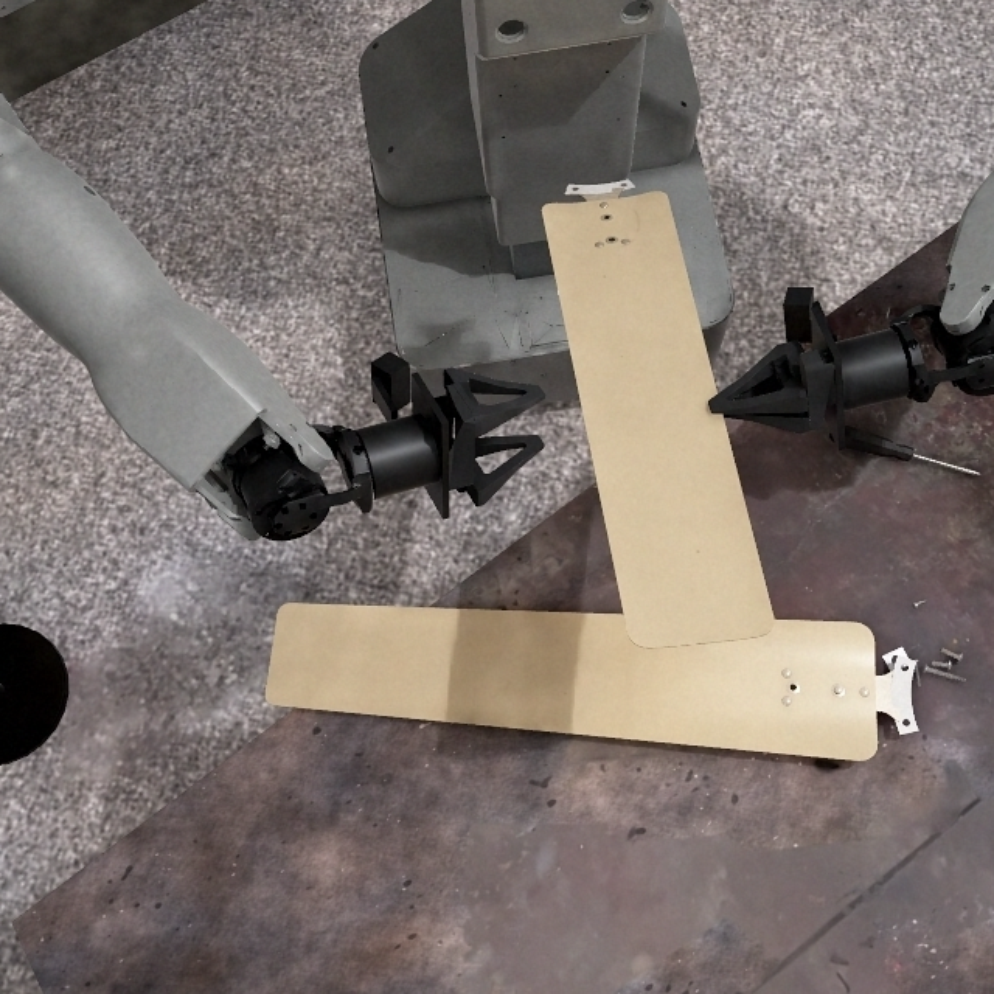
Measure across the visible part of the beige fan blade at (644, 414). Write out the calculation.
Physical size: about 10.5 cm
Edge pixels: (585, 427), (707, 402)
Size in pixels = sqrt((707 - 585)^2 + (427 - 402)^2) = 125 px
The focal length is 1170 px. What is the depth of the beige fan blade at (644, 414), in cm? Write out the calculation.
Depth = focal length * physical size / size in pixels = 1170 * 10.5 / 125 = 98.3 cm
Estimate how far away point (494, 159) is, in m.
1.401
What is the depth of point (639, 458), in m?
0.937
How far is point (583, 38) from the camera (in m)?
1.132
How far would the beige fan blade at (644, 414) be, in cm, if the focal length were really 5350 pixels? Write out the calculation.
Depth = focal length * physical size / size in pixels = 5350 * 10.5 / 125 = 449.4 cm
